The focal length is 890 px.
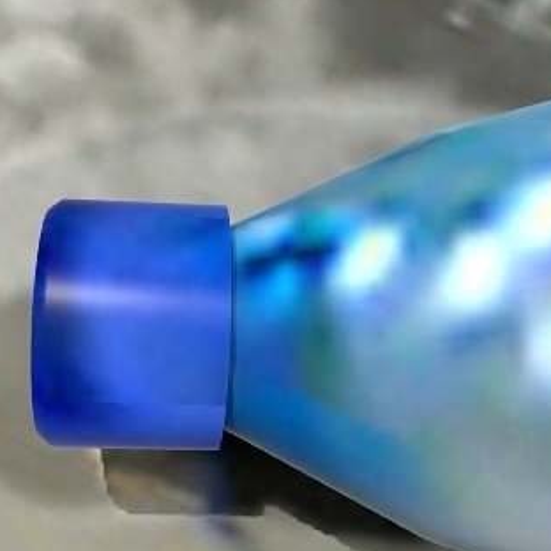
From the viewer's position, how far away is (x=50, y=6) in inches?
7.43

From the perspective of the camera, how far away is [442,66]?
19.8 cm

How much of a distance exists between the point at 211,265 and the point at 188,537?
0.238ft

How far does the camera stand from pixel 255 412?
4.87 inches

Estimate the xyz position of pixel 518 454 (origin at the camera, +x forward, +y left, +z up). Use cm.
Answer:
(11.1, -3.0, -2.2)

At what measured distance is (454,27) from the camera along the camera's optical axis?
0.659 feet

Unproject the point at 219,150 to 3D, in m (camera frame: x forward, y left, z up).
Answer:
(0.187, 0.012, 0.026)

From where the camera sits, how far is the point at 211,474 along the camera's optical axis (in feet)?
0.568

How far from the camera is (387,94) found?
0.640 feet

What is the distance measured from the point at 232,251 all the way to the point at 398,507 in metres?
0.043

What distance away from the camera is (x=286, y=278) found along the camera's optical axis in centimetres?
12.0

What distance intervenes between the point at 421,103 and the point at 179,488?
0.096 m

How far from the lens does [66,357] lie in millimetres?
115

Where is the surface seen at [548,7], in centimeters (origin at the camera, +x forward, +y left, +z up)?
(20.5, -6.2, 6.1)

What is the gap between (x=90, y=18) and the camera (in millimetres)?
189
